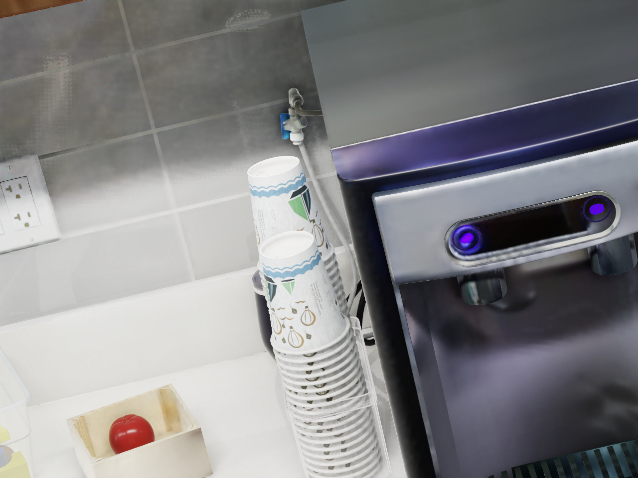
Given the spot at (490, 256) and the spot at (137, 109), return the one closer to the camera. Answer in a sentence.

Of the two, the spot at (490, 256) and the spot at (137, 109), the one nearest the camera is the spot at (490, 256).

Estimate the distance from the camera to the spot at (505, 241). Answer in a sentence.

From the lens, the spot at (505, 241) is about 2.51 m away.

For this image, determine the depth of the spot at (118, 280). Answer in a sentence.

In this image, the depth of the spot at (118, 280) is roughly 3.17 m.

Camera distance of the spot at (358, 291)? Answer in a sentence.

The spot at (358, 291) appears at a camera distance of 3.15 m.

